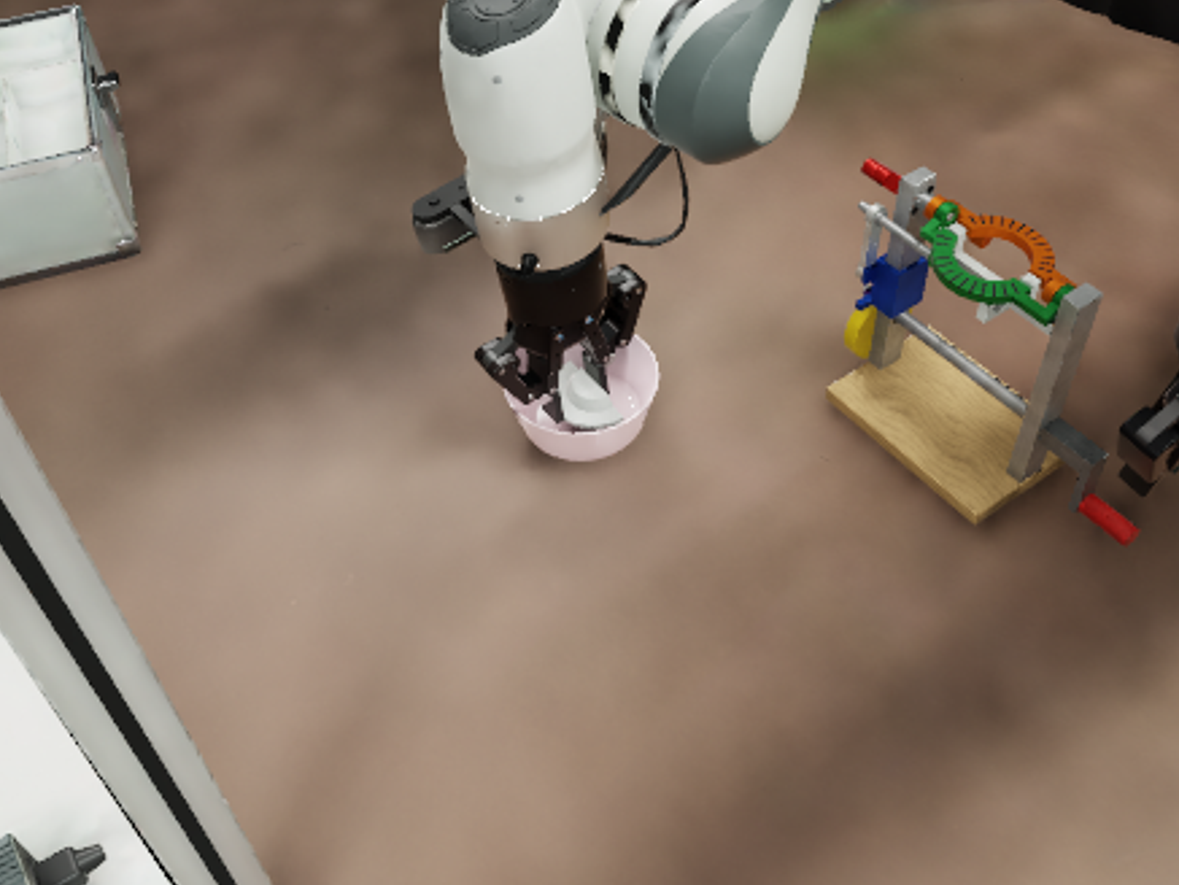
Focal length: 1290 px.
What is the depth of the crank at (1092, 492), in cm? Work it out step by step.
Actual size: about 9.1 cm
Opposite edges: (1059, 415), (1112, 536)
Apparent size = sqrt((1112 - 1059)^2 + (536 - 415)^2) = 132 px
Depth = focal length * actual size / apparent size = 1290 * 9.1 / 132 = 88.9 cm
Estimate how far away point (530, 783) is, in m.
0.83
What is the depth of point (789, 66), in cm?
74.5
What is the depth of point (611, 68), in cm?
76.6
